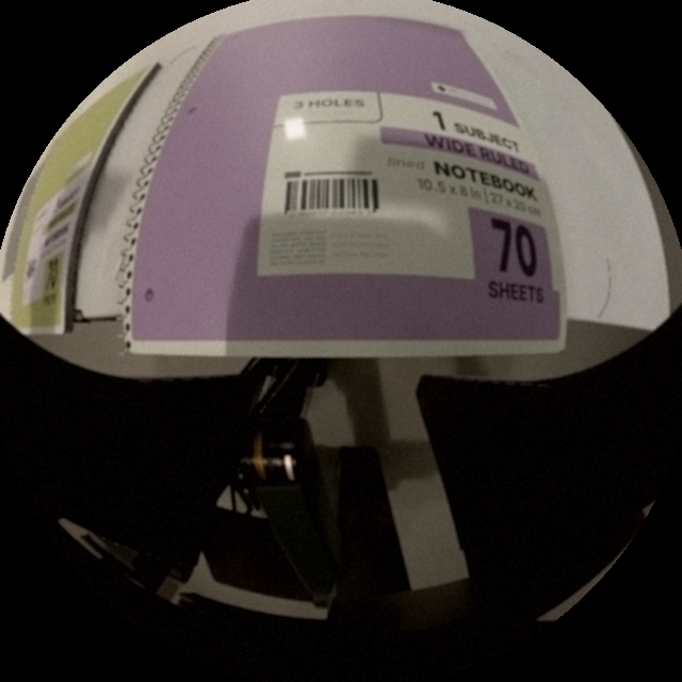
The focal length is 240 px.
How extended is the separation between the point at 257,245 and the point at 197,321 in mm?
35

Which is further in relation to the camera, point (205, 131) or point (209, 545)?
point (209, 545)

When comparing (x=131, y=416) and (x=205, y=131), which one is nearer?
(x=131, y=416)

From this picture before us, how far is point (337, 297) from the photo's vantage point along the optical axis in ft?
0.255

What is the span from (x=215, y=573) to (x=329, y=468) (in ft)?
1.957

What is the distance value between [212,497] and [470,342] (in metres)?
0.103

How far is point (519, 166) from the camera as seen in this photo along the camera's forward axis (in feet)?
0.235

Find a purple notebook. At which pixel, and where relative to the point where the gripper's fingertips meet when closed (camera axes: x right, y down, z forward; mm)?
[315, 120], offset (-8, -110, -29)

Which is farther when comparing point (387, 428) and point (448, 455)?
point (387, 428)

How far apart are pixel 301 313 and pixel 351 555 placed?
0.522m

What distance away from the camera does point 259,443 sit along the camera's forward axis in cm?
29.8

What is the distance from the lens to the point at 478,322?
0.078 m

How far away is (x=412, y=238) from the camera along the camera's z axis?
0.076 m

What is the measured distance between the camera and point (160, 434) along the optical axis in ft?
0.138

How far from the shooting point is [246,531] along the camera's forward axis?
41.5 centimetres

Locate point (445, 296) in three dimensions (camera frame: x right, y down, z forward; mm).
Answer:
(36, -15, 77)

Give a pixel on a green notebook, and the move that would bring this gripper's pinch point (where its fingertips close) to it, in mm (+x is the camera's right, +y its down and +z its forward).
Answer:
(67,327), offset (-172, -27, -17)

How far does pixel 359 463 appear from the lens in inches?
29.32

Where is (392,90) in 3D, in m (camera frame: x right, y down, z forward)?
(0.025, -0.120, 0.069)
